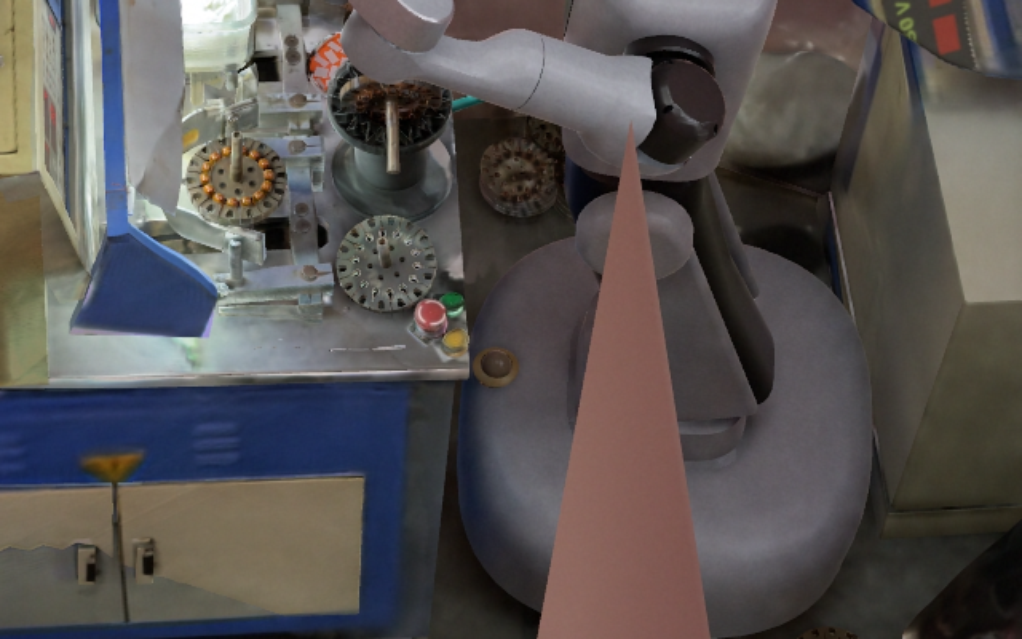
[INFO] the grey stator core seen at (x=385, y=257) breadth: 12 cm.
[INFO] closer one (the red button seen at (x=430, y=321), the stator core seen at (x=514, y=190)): The red button.
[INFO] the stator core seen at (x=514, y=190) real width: 11 cm.
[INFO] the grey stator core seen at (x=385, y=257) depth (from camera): 399 cm.
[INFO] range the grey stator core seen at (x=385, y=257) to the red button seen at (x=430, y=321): 9 cm.
